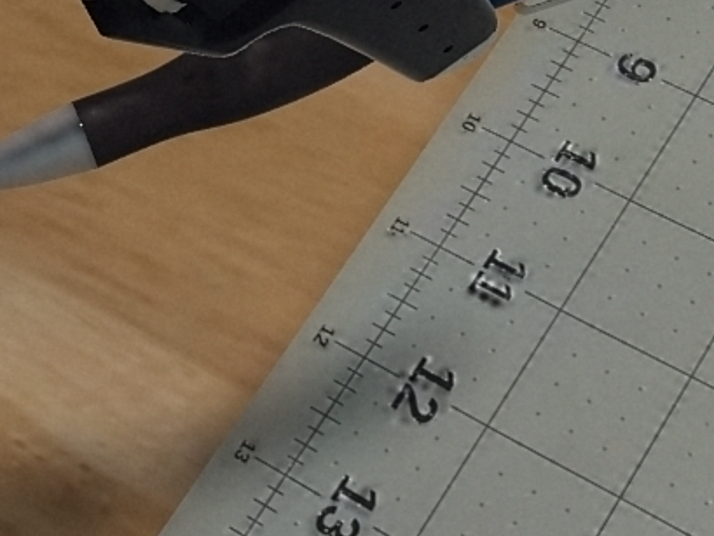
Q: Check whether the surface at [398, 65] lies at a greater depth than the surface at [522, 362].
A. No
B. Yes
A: A. No
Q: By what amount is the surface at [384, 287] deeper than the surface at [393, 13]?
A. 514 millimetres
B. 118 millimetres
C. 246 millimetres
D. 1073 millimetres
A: B. 118 millimetres
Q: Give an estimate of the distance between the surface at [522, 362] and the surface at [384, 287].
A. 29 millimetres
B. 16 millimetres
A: A. 29 millimetres
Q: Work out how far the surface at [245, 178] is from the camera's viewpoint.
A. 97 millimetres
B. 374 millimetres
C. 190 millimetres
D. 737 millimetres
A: B. 374 millimetres
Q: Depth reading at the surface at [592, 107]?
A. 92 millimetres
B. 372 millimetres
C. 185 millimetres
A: B. 372 millimetres
